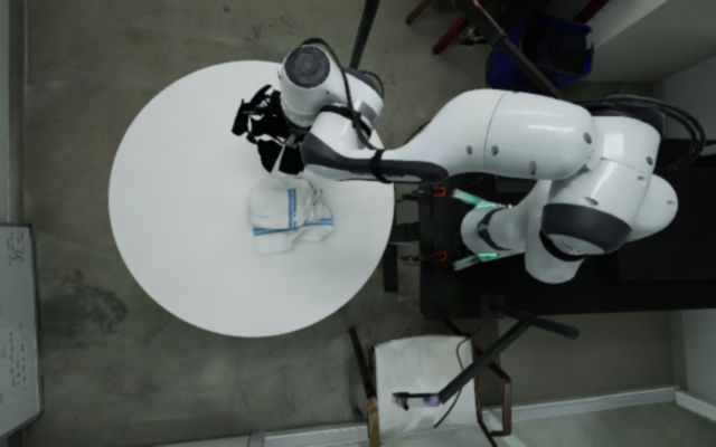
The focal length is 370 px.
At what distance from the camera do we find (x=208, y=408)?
1791 millimetres

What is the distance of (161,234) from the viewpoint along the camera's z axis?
1.137m

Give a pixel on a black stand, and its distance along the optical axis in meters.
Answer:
(358, 46), 0.835 meters

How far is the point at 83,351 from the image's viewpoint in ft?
5.654

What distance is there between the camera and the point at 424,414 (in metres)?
1.526

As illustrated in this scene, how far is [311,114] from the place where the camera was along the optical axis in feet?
2.151

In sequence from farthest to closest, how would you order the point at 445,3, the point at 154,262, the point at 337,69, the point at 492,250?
1. the point at 445,3
2. the point at 154,262
3. the point at 492,250
4. the point at 337,69

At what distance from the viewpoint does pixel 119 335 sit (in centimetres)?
174.9

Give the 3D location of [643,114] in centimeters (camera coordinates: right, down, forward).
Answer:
(35.5, -13.5, 45.4)

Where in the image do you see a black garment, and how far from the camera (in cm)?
(271, 151), 96.2 cm

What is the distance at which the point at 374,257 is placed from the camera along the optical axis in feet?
4.049

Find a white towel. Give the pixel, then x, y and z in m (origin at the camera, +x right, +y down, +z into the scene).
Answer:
(286,210), at (-0.225, -0.041, 1.158)

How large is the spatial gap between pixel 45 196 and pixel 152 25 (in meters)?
0.983

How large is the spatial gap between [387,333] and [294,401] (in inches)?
22.85

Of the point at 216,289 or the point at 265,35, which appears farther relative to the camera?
the point at 265,35

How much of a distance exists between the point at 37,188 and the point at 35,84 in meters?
0.500

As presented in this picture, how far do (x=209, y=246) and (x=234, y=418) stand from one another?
111.2 centimetres

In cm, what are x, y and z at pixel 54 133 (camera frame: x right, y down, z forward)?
(-145.3, -43.1, 175.0)

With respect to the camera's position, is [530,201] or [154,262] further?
[154,262]

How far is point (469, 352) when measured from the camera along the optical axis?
1546mm
